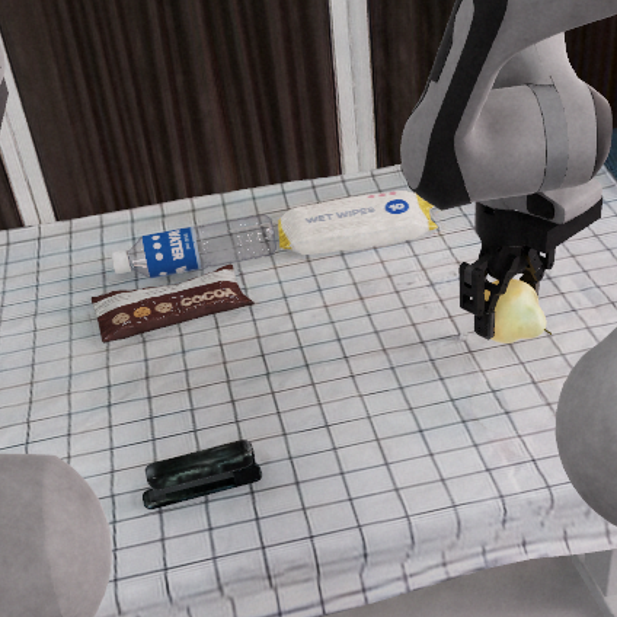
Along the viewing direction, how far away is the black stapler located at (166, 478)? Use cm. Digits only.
94.6
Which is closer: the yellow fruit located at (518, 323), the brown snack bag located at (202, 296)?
yellow fruit
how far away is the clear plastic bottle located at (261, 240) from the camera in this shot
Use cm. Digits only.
131.6
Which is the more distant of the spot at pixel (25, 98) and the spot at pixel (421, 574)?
spot at pixel (25, 98)
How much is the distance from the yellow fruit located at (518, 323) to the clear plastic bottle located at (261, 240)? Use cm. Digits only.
41.0
